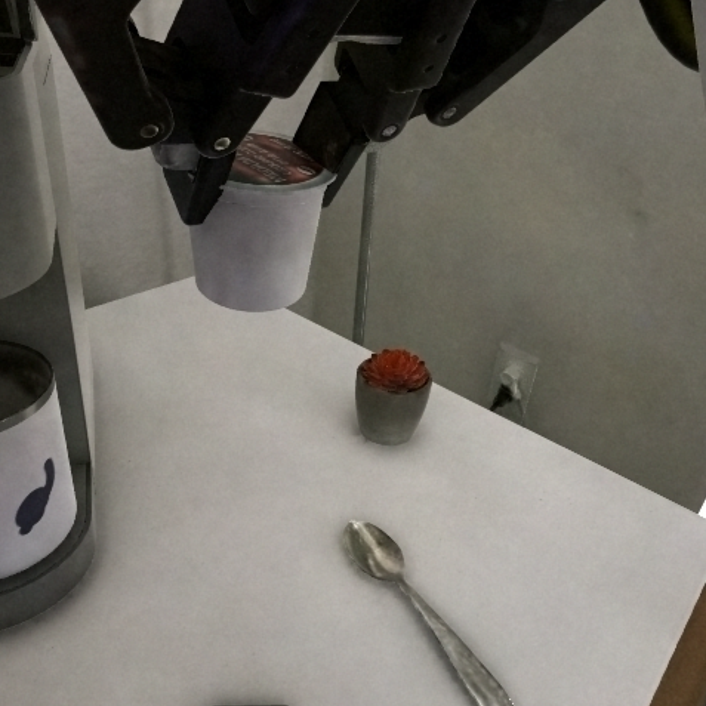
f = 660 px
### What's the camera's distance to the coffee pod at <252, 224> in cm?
19.3

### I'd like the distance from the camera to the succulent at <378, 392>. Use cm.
50.3

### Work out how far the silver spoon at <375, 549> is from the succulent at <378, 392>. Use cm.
12.2

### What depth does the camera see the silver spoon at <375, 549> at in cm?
43.3

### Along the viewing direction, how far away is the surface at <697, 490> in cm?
89.4

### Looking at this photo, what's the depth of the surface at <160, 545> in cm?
42.5

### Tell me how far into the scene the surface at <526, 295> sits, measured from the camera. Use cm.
97.3

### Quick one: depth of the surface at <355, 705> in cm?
34.2

